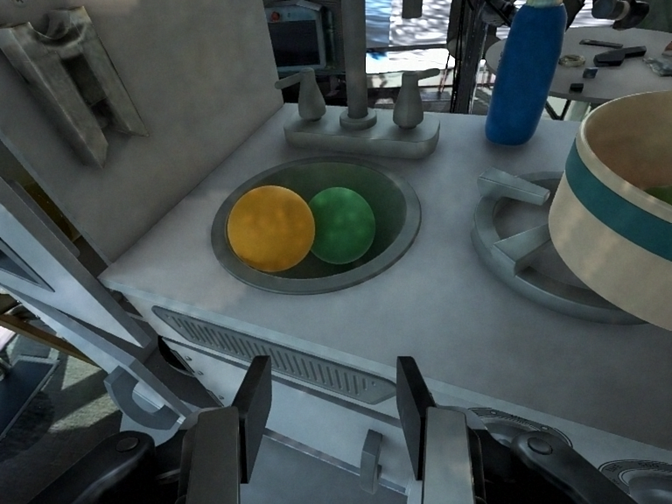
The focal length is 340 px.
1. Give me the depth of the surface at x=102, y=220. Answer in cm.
24.3
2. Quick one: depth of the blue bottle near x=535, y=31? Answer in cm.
25.6
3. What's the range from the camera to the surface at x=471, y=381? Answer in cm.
17.1
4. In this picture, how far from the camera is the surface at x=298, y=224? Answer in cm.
24.2
